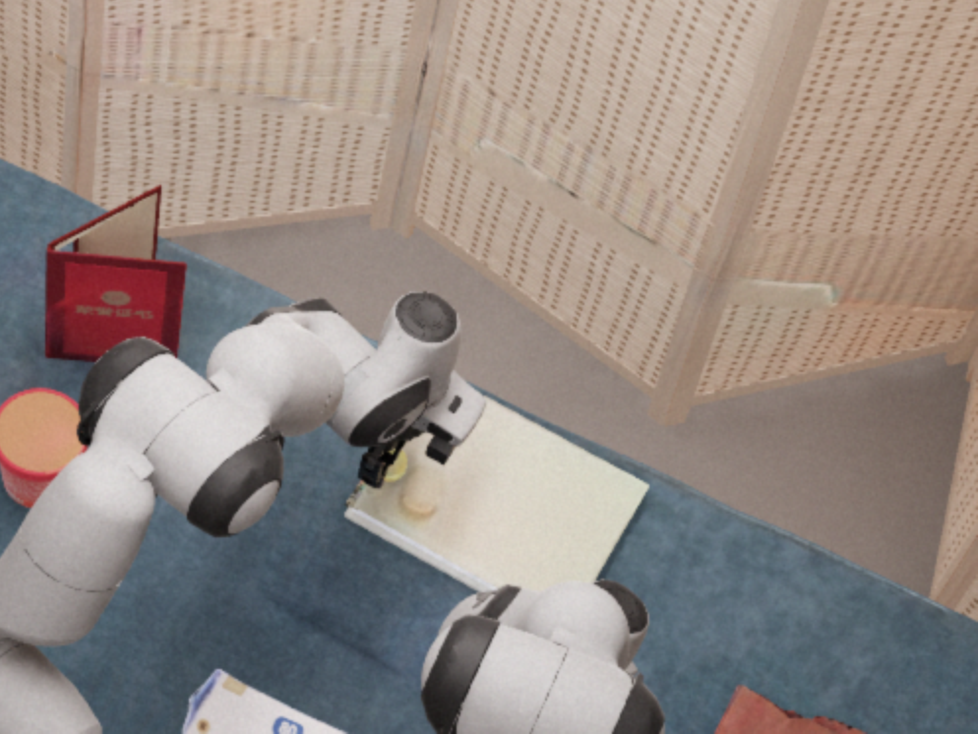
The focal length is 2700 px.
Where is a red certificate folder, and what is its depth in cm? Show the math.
Position in the image: (113, 244)
Edges: (45, 273), (184, 273)
Size in pixels = 184 - 45 = 139 px
Actual size ≈ 16.1 cm
Distance from the camera = focal length · actual size / size in pixels = 2700 · 16.1 / 139 = 312.7 cm
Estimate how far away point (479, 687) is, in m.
2.328
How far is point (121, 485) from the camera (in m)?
2.503
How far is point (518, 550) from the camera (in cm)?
316.2
